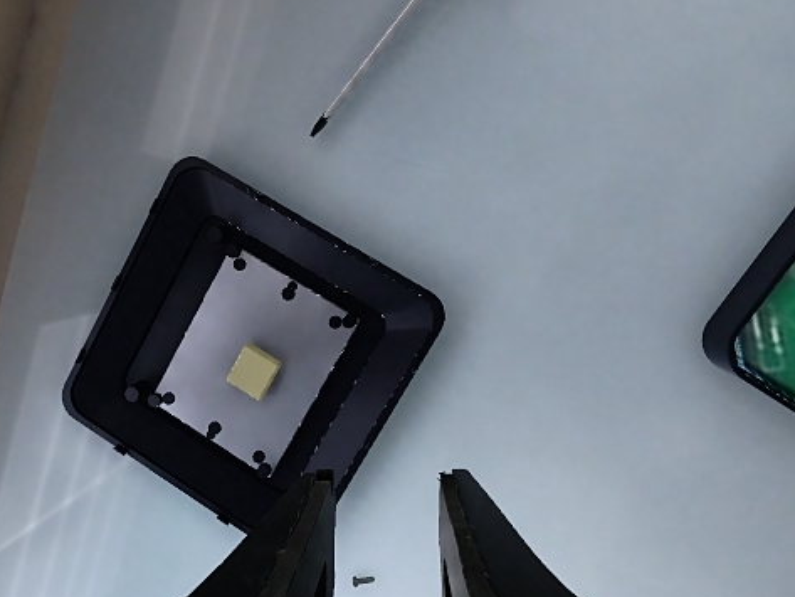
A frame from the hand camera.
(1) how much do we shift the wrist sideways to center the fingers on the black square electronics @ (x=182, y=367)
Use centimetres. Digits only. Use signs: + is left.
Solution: 7.4
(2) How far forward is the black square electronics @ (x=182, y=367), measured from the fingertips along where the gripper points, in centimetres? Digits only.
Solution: 9.1
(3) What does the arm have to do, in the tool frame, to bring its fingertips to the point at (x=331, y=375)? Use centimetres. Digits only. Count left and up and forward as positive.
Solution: 2.0, -3.3, 9.0
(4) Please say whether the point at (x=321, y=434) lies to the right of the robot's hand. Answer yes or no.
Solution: no
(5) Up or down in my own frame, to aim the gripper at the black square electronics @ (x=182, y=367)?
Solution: down
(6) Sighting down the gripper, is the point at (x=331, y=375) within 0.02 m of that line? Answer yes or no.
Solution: no
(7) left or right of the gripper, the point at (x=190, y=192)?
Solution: left
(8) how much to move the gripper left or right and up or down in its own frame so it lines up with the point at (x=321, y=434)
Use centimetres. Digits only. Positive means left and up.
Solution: 2.4, -5.3
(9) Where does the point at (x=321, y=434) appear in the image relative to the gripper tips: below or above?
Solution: above
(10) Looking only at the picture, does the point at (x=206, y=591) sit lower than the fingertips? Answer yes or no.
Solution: yes
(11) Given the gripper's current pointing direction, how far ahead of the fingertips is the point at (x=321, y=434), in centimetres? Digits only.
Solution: 8.4
